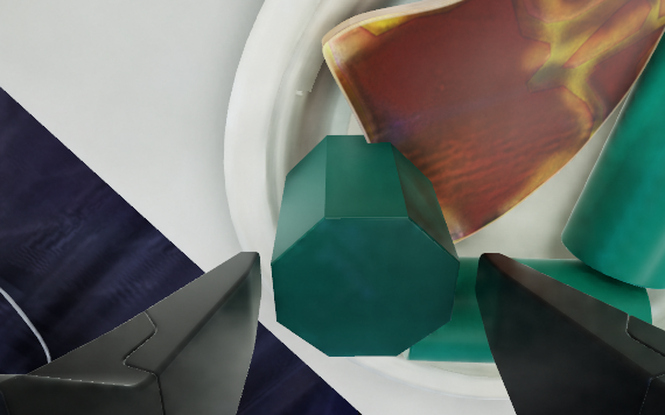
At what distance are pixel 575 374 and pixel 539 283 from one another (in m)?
0.02

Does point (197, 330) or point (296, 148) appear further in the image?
point (296, 148)

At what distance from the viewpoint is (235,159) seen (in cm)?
12.3

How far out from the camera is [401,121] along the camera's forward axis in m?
0.12

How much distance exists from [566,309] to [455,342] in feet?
0.17

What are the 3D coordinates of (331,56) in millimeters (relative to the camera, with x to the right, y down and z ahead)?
(0, -34, 110)

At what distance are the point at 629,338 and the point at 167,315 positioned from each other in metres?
0.07

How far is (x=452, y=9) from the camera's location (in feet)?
0.35

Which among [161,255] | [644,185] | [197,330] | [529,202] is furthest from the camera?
[161,255]

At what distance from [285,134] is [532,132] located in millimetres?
61

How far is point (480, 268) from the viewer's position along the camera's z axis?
0.11 m

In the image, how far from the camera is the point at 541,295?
82mm

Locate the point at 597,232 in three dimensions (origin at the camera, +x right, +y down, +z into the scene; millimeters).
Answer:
(66, 6, 124)

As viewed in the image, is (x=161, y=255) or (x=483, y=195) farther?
(x=161, y=255)

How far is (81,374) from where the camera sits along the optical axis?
5.7 cm

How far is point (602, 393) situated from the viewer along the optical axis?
0.216 feet

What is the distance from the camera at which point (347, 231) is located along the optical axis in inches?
3.67
